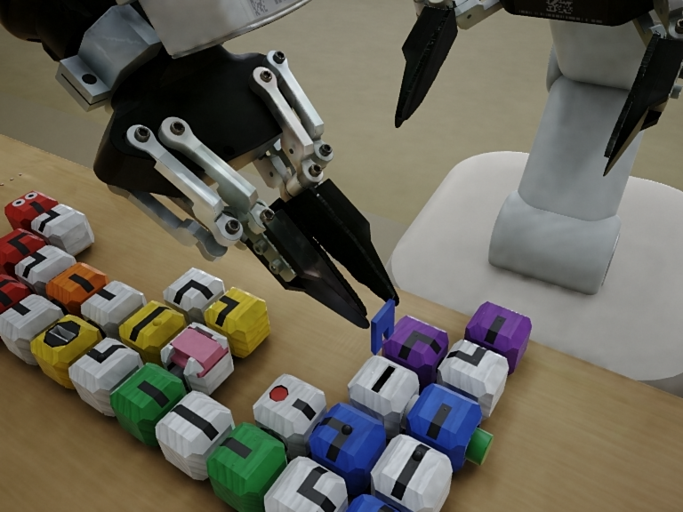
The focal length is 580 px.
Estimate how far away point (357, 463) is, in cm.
24.4
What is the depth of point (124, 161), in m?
0.205
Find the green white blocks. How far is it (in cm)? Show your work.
Position in the image: (221, 450)
Opposite edges: (177, 467), (222, 405)
Size in the image = sqrt((222 - 177)^2 + (467 - 405)^2) = 77 px
True size: about 3.4 cm
Distance = focal length * true size / size in the image = 580 * 3.4 / 77 = 25.6 cm
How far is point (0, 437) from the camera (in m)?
0.292
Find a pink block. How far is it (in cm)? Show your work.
Position in the image: (185, 343)
Opposite edges: (174, 339), (215, 363)
Size in the image = sqrt((215 - 174)^2 + (363 - 339)^2) = 48 px
True size: about 2.5 cm
Distance = focal length * true size / size in the image = 580 * 2.5 / 48 = 30.2 cm
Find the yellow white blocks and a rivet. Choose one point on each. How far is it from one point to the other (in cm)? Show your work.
Yellow white blocks: at (147, 338), depth: about 30.1 cm
Rivet: at (479, 436), depth: about 25.8 cm
Gap in the image plane: about 16.7 cm
Depth gap = 30.1 - 25.8 = 4.3 cm
Straight-line distance = sqrt(gap in the image plane^2 + depth gap^2) = sqrt(16.7^2 + 4.3^2) = 17.2 cm
